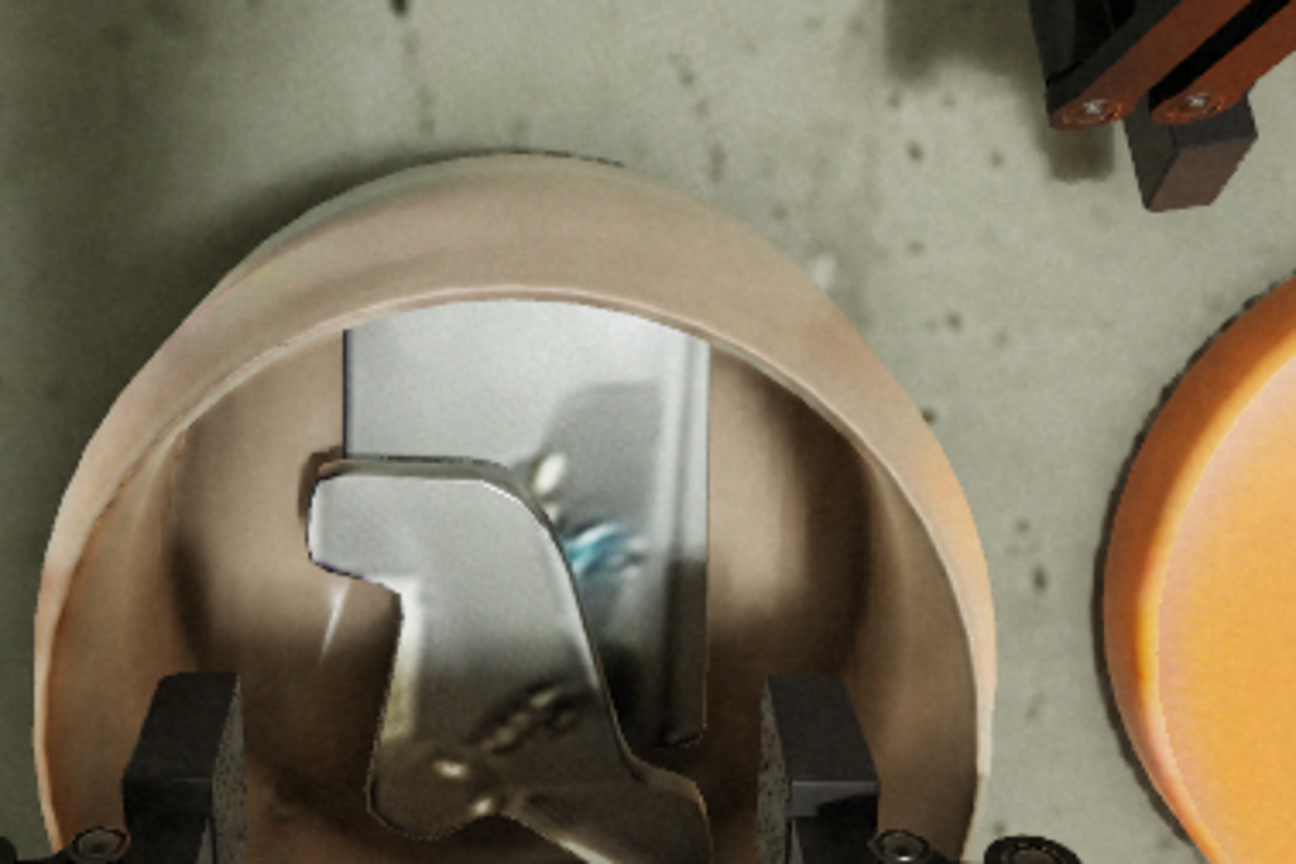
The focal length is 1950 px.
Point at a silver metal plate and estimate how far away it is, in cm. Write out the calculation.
Pixel: (584, 570)
Edges: (384, 588), (709, 588)
Span in the image = 709 − 384 = 325 px
Real span ≈ 3.7 cm
Depth = focal length × real span ÷ span in the image = 1950 × 3.7 ÷ 325 = 22.2 cm
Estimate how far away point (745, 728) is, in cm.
22.7
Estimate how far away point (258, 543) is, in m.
0.223
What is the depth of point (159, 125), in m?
0.219
